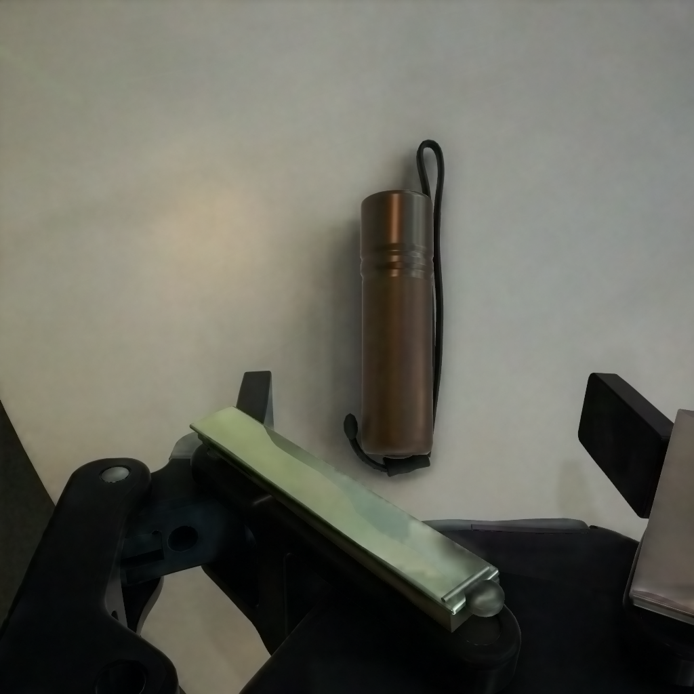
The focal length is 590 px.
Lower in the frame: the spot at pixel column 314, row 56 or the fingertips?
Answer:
In the frame, the fingertips appear lower than the spot at pixel column 314, row 56.
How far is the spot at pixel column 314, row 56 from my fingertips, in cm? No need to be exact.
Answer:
Straight-line range from the fingertips to the spot at pixel column 314, row 56: 15 centimeters.
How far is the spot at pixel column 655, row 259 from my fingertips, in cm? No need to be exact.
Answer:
Straight-line range from the fingertips to the spot at pixel column 655, row 259: 13 centimeters.
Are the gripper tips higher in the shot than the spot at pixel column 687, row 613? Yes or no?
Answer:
Yes.
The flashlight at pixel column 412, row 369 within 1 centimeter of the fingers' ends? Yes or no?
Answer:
No
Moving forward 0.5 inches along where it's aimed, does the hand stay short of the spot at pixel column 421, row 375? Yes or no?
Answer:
Yes
